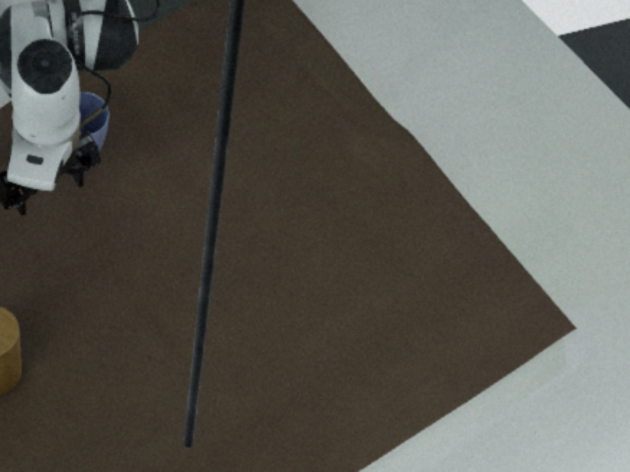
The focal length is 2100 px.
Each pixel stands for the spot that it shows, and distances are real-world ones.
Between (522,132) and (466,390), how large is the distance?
469 mm

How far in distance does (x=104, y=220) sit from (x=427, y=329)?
0.515 metres

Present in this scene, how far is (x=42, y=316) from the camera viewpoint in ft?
10.154

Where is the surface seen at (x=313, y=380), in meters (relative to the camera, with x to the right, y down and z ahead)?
(-0.002, 0.212, 3.086)

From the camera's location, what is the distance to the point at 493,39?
3.420 metres

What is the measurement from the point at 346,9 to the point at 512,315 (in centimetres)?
59.6

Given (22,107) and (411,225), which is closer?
(22,107)

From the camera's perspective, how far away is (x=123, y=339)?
309.0 cm

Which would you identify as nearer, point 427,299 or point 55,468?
point 55,468

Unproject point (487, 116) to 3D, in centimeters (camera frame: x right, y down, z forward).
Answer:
(27.5, -19.0, 334.7)

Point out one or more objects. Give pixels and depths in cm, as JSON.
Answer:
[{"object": "brown bamboo cup", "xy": [2, 365], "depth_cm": 294.7}]

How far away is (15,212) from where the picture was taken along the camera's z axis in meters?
3.174

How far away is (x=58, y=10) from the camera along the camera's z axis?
8.870 ft

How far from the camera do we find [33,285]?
311.9 centimetres

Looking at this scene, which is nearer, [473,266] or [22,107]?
[22,107]

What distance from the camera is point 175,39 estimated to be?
334.6 cm

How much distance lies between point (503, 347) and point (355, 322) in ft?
0.740

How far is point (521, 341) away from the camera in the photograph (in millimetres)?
3157
